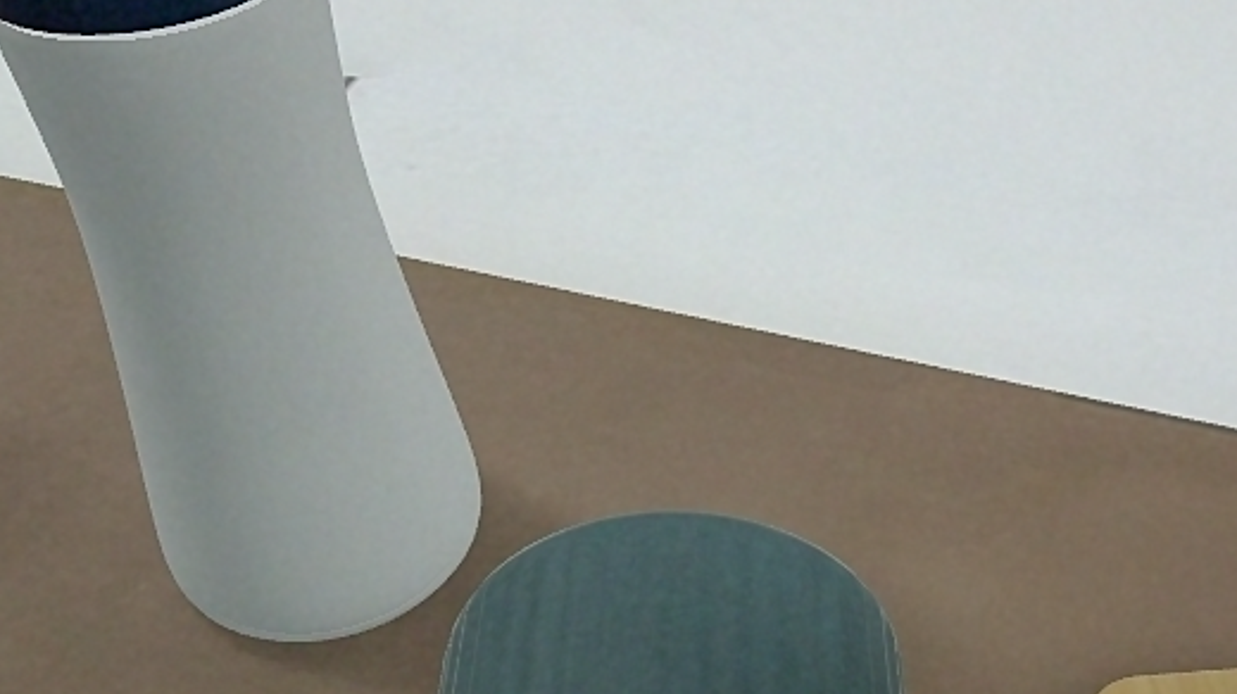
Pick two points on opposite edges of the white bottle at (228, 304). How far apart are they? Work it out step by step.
Actual size ≈ 5.4 cm
Edges: (112, 340), (394, 255)
Size in pixels = √((394 - 112)² + (340 - 255)²) = 295 px
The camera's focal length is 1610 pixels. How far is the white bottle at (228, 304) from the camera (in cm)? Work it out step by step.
Distance from the camera = focal length × actual size / size in pixels = 1610 × 5.4 / 295 = 29.5 cm
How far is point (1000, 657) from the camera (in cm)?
33.8
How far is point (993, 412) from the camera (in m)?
0.393
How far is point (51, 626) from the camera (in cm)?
34.8
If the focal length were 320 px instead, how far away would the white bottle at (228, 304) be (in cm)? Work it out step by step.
Distance from the camera = focal length × actual size / size in pixels = 320 × 5.4 / 295 = 5.9 cm
